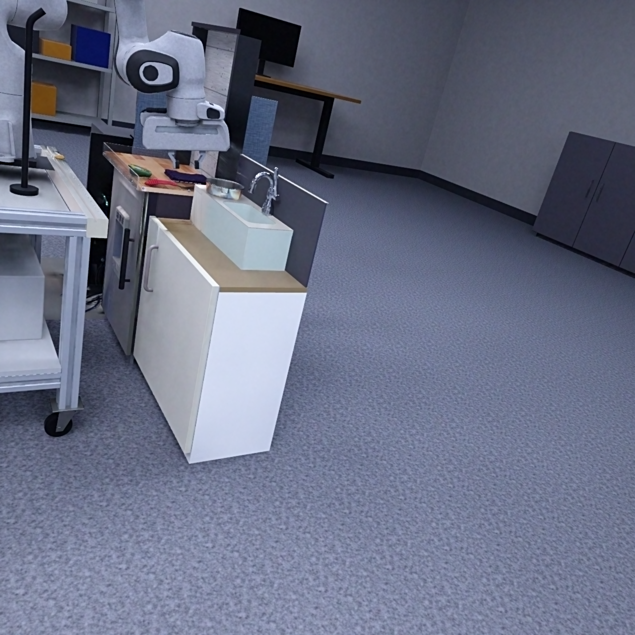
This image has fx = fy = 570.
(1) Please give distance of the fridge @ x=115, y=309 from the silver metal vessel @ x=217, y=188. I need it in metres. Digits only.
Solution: 0.55
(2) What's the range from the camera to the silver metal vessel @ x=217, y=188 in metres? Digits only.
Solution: 1.37
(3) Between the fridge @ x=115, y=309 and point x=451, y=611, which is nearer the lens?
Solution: point x=451, y=611
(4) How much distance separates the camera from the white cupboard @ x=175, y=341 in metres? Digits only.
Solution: 1.31
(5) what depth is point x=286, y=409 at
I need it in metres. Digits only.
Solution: 1.59
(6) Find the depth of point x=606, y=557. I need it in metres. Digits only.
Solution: 1.32
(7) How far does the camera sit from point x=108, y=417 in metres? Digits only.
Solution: 1.37
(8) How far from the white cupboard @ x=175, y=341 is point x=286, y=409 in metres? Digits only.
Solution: 0.42
